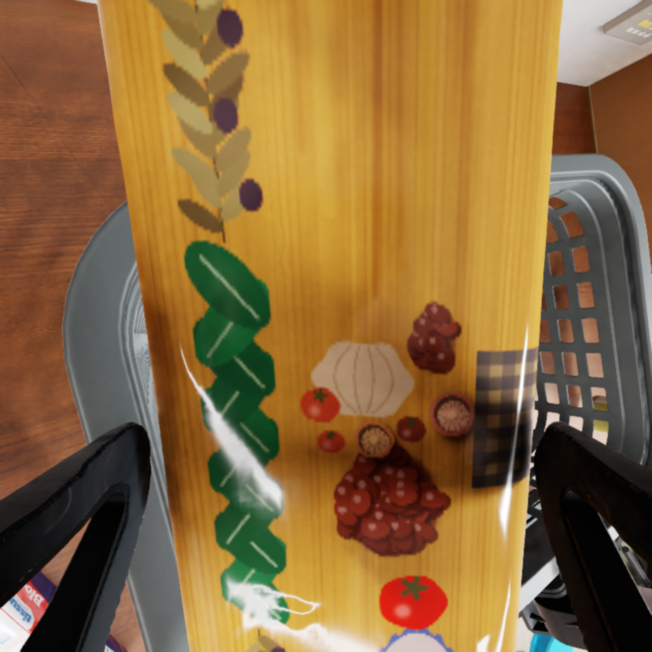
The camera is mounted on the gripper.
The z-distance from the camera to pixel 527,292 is 8.0 cm.
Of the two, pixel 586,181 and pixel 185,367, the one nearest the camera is pixel 185,367.
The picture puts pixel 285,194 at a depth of 7.1 cm.
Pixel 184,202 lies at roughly 7.0 cm from the camera.
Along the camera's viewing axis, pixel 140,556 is 14.6 cm out.
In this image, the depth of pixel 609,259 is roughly 35.6 cm.
